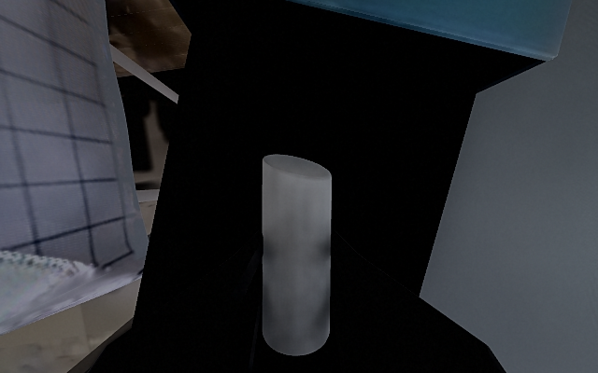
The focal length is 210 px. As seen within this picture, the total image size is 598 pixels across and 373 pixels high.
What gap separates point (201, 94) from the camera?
10.5cm

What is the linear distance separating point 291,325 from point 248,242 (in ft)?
0.131

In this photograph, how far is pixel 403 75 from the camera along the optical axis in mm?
136

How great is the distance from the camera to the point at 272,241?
0.297 feet

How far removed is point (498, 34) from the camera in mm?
74

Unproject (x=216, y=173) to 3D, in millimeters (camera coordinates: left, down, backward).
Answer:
(54, -8, -136)

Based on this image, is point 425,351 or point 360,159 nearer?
point 425,351

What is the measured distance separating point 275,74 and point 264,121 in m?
0.032

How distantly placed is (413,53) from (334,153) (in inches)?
3.29

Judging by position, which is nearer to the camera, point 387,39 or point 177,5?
point 177,5

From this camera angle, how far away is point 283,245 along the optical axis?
88 millimetres

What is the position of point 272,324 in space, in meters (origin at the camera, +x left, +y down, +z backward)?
(0.012, 0.061, -0.092)

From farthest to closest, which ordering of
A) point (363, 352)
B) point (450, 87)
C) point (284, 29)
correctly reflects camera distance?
1. point (284, 29)
2. point (450, 87)
3. point (363, 352)

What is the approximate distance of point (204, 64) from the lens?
0.331 ft

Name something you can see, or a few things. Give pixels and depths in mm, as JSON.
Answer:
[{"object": "small white cylinder", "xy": [287, 320], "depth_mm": 89}]

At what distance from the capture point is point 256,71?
0.441ft

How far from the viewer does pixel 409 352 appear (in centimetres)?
4.0

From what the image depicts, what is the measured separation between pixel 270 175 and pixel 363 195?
2.91 inches
